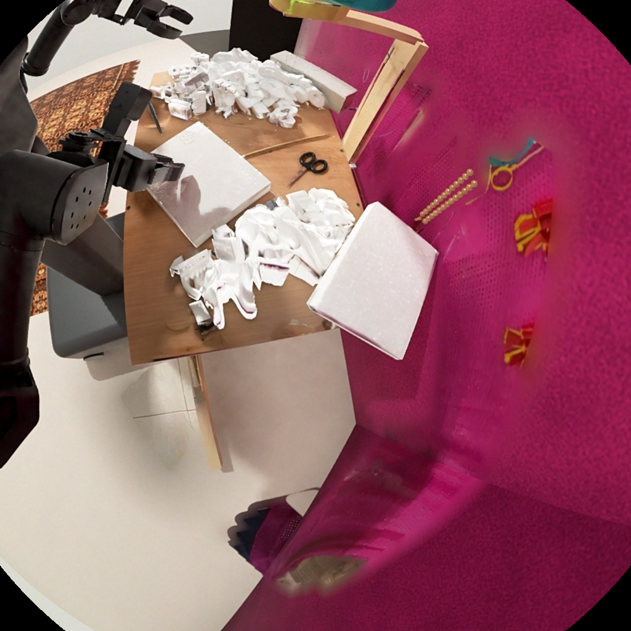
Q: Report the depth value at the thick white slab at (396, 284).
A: Approx. 0.484 meters.
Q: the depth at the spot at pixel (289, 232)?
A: Approx. 0.437 meters.
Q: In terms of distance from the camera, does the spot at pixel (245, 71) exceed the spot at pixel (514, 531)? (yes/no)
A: Yes.
